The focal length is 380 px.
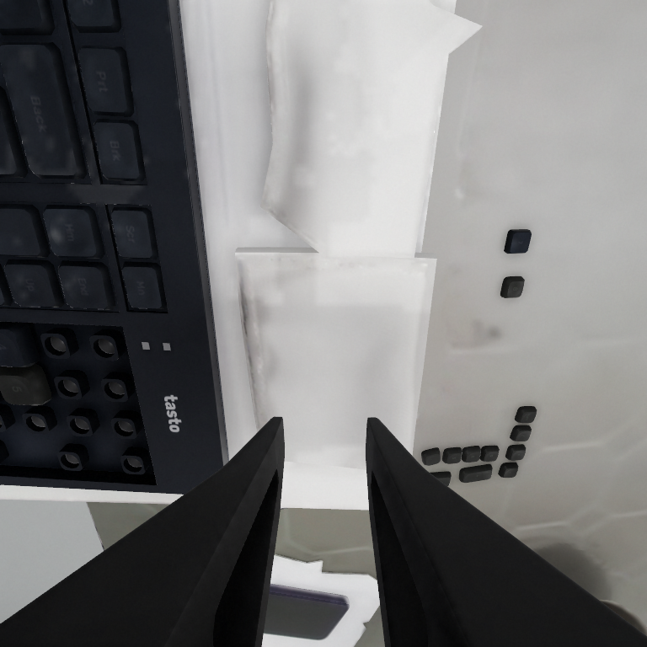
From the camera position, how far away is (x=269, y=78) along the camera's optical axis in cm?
11.2

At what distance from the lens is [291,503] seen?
0.189 m

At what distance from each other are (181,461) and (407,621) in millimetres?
115

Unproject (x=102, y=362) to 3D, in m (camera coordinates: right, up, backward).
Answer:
(-0.089, -0.016, -0.154)

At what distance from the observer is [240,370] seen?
0.525ft

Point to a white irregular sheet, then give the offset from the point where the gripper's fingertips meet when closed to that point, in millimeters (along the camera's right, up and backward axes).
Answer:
[376,123], offset (15, 93, -1)

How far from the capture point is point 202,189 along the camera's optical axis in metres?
0.131

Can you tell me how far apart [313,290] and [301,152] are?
0.045 meters

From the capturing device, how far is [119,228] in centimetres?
12.4

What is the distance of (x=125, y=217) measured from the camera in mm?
122

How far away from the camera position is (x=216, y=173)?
0.129 metres

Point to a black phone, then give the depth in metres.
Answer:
(286, 605), 0.451 metres

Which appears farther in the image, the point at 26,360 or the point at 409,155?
the point at 26,360

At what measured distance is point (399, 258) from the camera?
0.430ft

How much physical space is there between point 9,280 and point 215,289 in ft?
0.226

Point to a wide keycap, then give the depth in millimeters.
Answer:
[465, 475], 402 millimeters

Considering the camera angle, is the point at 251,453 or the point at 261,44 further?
the point at 261,44

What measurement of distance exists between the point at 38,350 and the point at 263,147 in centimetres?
12.0

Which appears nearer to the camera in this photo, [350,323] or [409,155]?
[409,155]

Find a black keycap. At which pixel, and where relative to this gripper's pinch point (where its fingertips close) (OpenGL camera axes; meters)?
(509,286), offset (0.151, 0.063, -0.198)

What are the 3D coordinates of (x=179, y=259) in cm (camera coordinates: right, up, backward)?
(-4.8, 2.2, -12.7)
